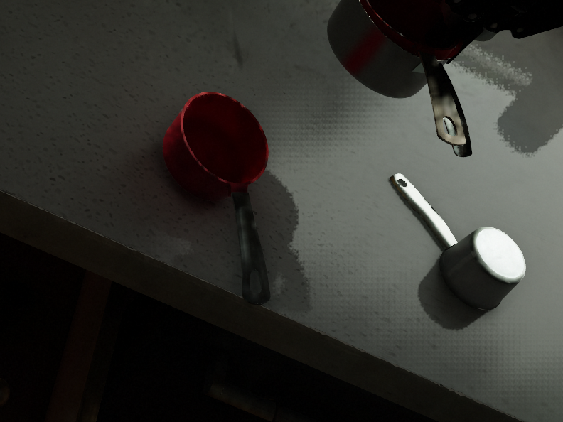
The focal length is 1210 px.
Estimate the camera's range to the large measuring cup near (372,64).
Close to 78.0 cm.

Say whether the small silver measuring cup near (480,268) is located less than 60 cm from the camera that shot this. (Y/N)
N.

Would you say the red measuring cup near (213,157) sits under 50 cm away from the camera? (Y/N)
N.

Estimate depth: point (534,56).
110.3 cm.

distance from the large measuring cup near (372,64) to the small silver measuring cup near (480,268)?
Straight line: 16.4 cm.

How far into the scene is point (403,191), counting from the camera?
88.7 cm from the camera.

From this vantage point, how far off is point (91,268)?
74.4 cm or so.

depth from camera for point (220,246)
About 76.5 cm.

